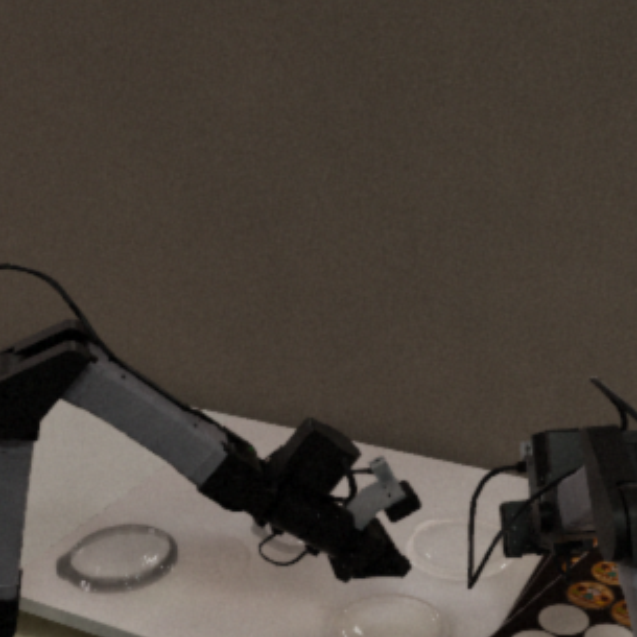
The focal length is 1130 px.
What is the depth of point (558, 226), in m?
1.558
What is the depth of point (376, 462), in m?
1.317
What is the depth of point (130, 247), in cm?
191.9
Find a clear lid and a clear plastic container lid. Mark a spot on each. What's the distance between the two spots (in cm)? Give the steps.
Clear lid: at (107, 550), depth ≈ 156.2 cm
Clear plastic container lid: at (374, 617), depth ≈ 143.1 cm
Difference across the image ≈ 37.9 cm
Depth difference = 156.2 - 143.1 = 13.1 cm
Total distance = √(difference across the image² + depth difference²) = √(37.9² + 13.1²) = 40.1 cm
